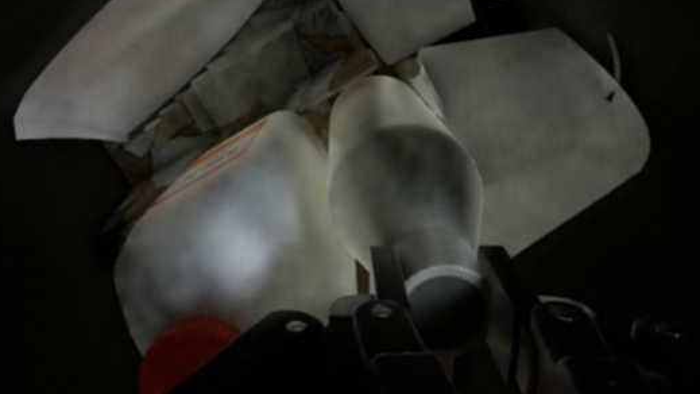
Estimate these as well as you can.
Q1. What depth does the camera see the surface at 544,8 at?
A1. 38.6cm

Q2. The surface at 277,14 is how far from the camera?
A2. 39.4cm

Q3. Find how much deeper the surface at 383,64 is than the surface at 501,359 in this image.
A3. 26.2cm

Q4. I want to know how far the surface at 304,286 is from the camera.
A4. 22.4cm

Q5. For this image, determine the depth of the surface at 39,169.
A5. 34.1cm

